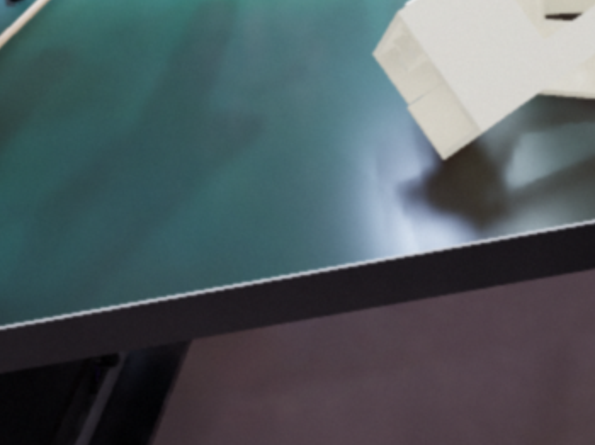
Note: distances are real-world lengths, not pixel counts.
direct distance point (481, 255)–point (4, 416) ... 700 millimeters
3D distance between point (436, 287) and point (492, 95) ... 71 millimeters
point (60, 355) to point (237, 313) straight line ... 67 millimeters
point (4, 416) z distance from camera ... 930 millimeters
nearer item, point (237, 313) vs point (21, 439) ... point (237, 313)
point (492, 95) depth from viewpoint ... 316 millimeters
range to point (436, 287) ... 345 millimeters
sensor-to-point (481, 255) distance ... 335 millimeters
